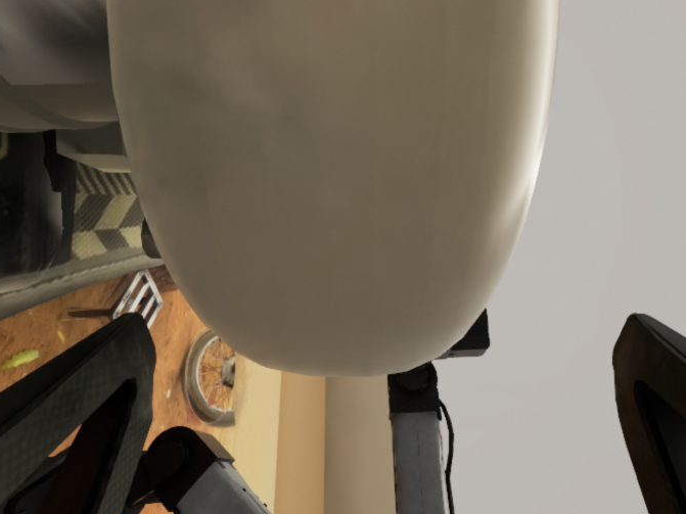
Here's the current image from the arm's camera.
gripper tip distance to the point at (31, 9) = 8.9 centimeters.
